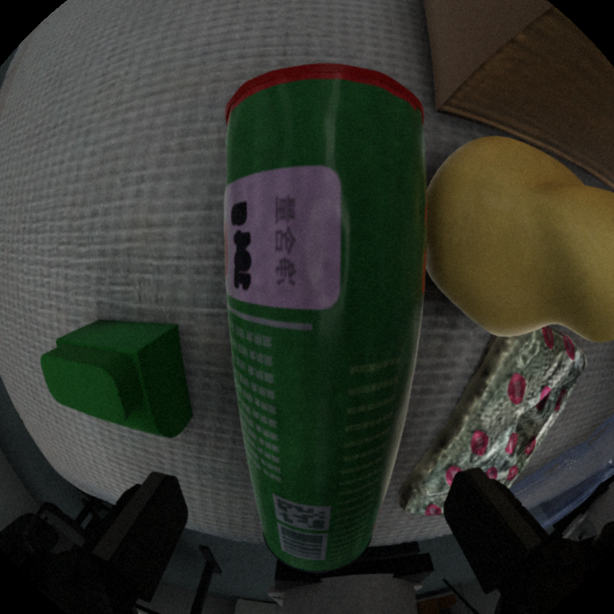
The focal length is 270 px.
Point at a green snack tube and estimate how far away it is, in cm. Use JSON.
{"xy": [324, 186], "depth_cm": 5.2}
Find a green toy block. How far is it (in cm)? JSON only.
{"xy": [148, 392], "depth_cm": 9.9}
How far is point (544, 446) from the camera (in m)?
0.15
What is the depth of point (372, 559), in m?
0.19
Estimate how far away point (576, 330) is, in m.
0.04
